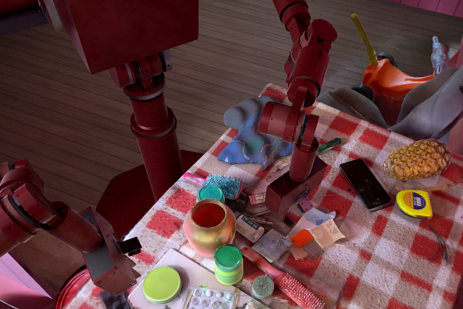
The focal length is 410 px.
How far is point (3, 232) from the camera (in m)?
0.52
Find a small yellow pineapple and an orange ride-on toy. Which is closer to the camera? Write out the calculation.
Small yellow pineapple: at (402, 163), depth ≈ 106.1 cm
Orange ride-on toy: at (389, 85), depth ≈ 233.6 cm
Depths: 106.1 < 233.6
Answer: small yellow pineapple
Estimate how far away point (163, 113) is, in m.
1.23
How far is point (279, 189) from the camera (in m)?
0.84
